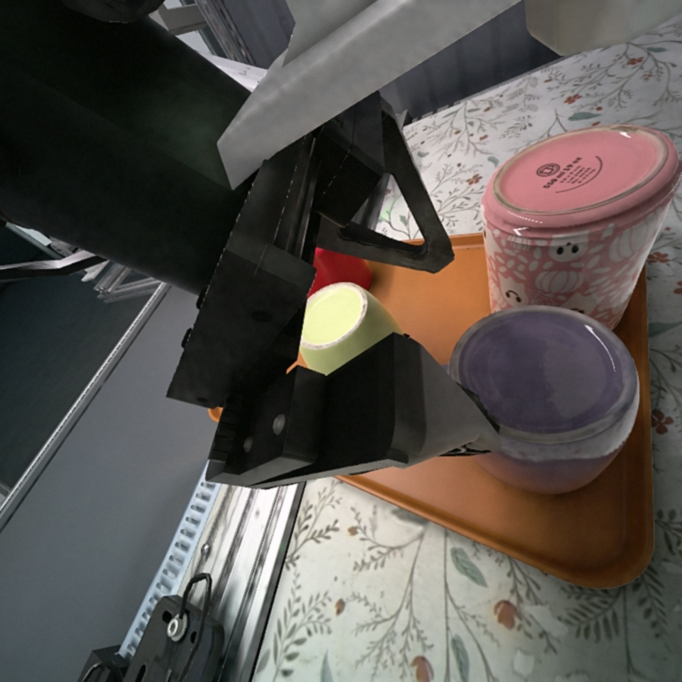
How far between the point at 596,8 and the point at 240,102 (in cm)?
6.4

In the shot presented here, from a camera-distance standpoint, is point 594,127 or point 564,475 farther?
point 594,127

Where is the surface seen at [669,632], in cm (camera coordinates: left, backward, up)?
(-15.4, -13.8, -13.7)

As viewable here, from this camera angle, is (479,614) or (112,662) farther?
(112,662)

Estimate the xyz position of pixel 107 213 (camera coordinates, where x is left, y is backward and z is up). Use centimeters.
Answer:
(4.9, -6.1, 2.7)

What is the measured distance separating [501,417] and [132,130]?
15.8 cm

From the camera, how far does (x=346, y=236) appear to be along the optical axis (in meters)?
0.151

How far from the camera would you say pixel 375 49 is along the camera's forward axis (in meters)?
0.043

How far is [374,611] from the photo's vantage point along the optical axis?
0.190m

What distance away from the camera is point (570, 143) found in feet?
0.563

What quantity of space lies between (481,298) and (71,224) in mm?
286

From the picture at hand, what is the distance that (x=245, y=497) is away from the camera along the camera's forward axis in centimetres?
27.8

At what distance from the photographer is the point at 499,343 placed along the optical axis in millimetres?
156

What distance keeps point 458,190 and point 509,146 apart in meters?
0.091

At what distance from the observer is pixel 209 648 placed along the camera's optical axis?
19.7 centimetres

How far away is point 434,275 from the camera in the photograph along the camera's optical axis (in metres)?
0.318

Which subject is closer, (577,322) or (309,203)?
(309,203)

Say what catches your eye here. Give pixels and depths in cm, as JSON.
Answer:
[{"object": "pink mug", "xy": [562, 187], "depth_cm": 15.8}]
